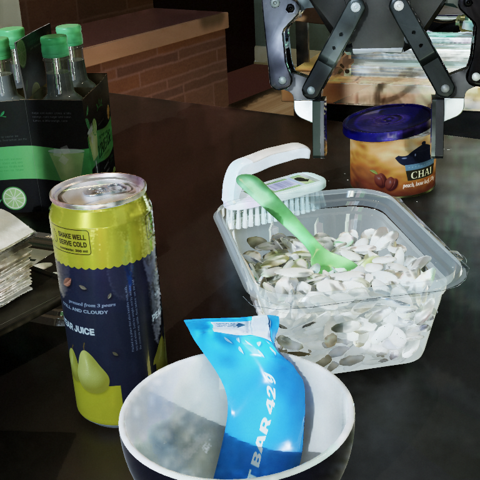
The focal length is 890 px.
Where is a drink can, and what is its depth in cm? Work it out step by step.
Location: (115, 287)
Endpoints: (62, 307), (160, 292)
Apparent size = √((160 - 62)² + (307 - 292)²) = 99 px
Physical size ≈ 5.6 cm
Distance = focal length × physical size / apparent size = 890 × 5.6 / 99 = 50.3 cm
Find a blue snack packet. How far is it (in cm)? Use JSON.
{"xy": [245, 344], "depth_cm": 47.8}
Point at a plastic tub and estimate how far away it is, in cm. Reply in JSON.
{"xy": [317, 306], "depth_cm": 52.8}
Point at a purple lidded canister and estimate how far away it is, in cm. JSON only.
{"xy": [370, 130], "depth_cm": 85.2}
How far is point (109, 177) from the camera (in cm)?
52.3
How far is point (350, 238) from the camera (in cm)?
68.5
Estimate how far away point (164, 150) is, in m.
1.051
